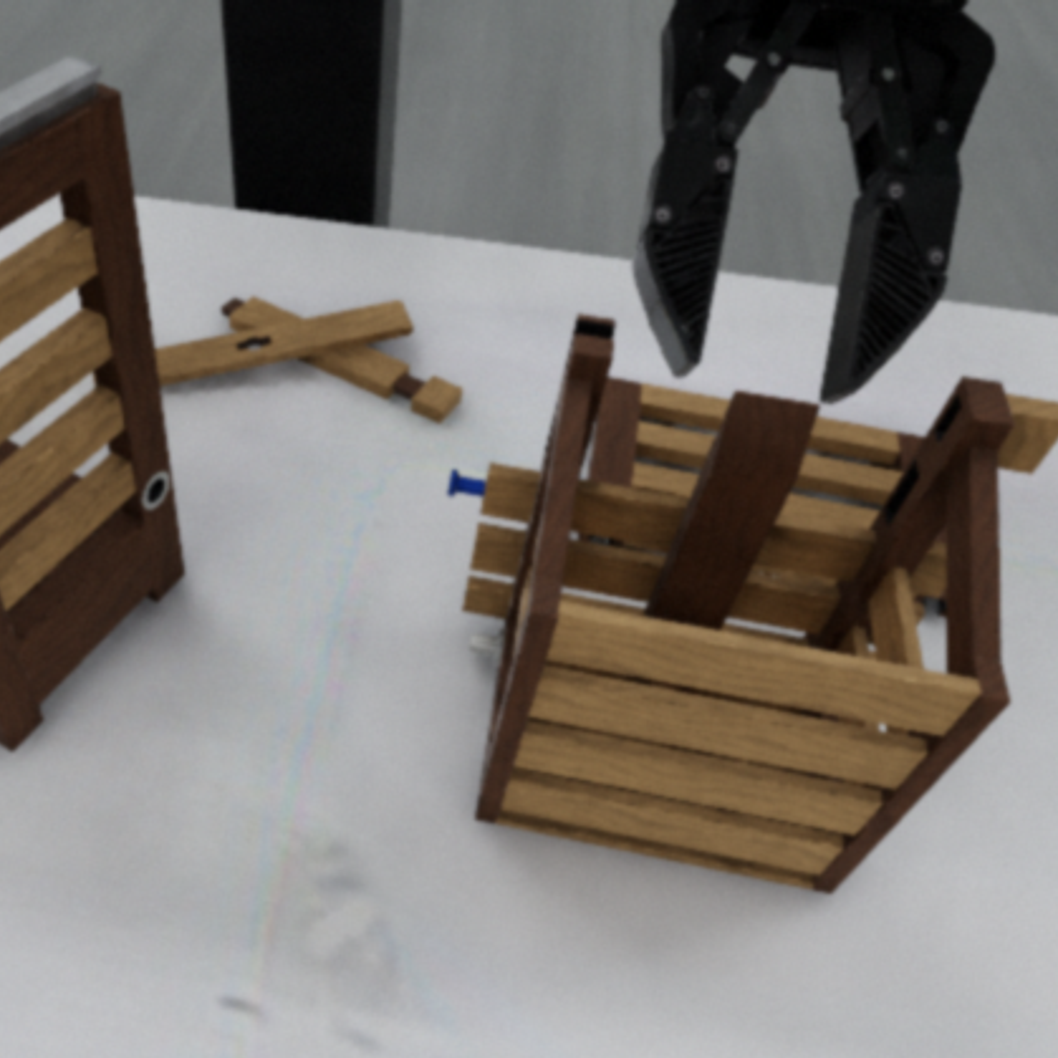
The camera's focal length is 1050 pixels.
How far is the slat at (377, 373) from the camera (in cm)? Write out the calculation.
Real size ≈ 7.4 cm
Opposite edges: (327, 351), (454, 407)
Size in pixels = √((454 − 327)² + (407 − 351)²) = 139 px
Depth = focal length × real size / size in pixels = 1050 × 7.4 / 139 = 55.9 cm
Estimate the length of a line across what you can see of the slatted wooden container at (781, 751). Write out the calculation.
Real size ≈ 17.9 cm
Opposite edges: (474, 546), (1001, 656)
Size in pixels = √((1001 − 474)² + (656 − 546)²) = 538 px
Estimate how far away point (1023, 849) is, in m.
0.389
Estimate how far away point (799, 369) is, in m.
0.571
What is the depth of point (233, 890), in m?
0.363
